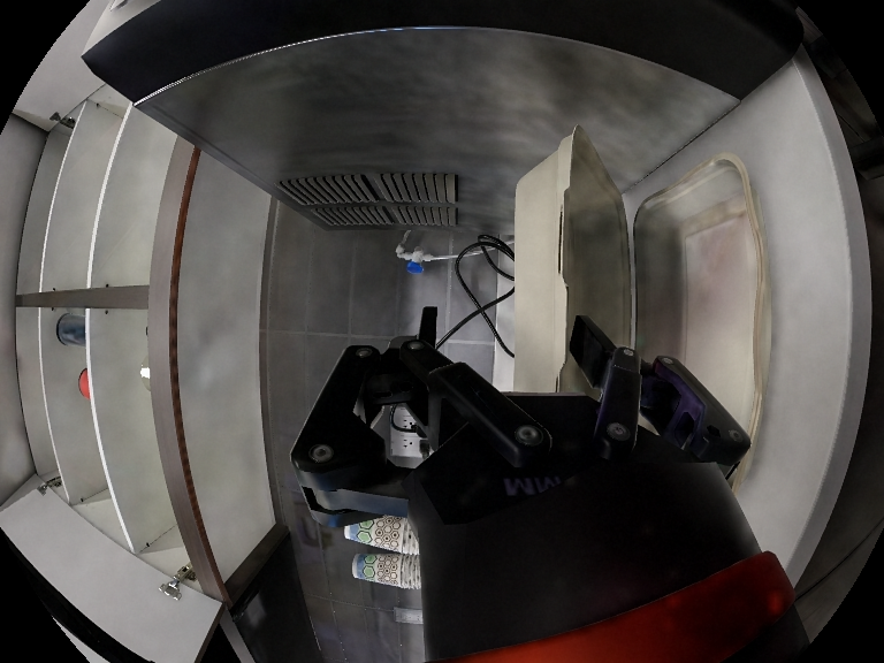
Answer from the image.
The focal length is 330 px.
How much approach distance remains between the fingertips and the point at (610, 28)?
Around 0.9 centimeters forward.
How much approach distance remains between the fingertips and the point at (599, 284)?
Around 10.0 centimeters forward.
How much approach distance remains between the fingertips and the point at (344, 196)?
Around 27.4 centimeters forward.
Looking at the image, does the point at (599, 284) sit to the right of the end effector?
yes
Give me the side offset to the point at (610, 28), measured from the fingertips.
5.6 centimeters to the right, more or less.
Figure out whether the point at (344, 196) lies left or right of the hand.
Easy: left.
